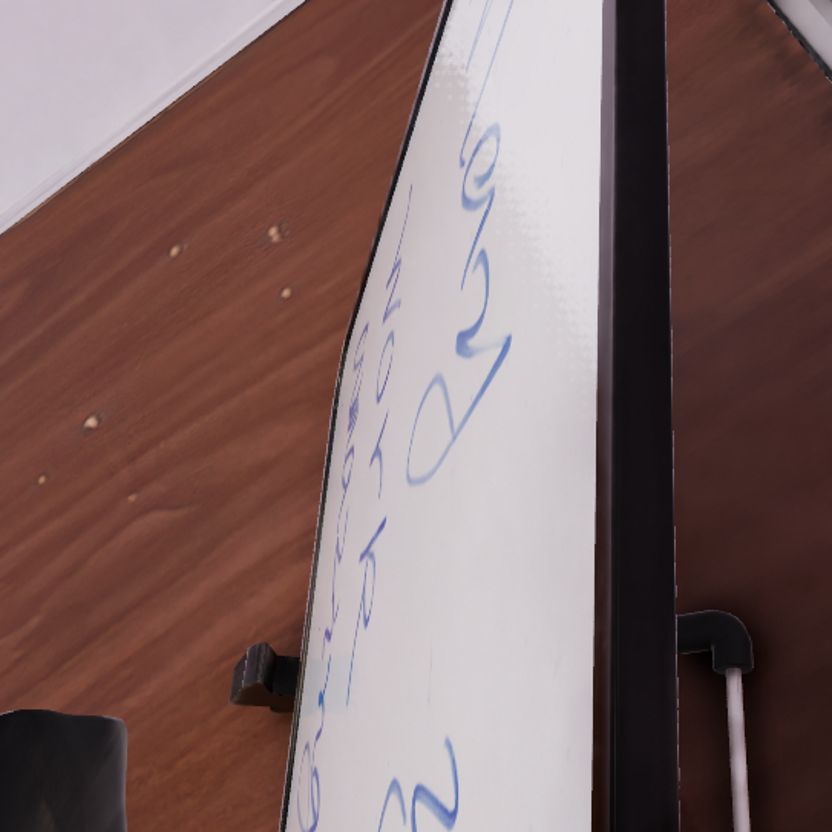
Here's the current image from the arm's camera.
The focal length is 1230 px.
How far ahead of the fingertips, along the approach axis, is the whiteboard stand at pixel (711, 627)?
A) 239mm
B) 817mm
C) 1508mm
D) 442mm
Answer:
A
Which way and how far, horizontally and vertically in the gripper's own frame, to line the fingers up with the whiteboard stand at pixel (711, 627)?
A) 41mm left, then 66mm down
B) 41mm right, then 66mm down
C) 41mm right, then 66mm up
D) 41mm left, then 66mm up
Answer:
B
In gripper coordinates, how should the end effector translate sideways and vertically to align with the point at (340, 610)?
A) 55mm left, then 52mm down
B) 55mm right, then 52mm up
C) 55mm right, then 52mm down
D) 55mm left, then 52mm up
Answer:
A
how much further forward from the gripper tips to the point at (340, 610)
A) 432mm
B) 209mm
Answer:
B
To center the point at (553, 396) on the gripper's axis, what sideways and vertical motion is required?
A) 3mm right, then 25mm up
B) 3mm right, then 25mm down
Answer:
A
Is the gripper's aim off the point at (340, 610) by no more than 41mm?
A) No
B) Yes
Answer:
A
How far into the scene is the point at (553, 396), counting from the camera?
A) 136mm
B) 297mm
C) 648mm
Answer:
A
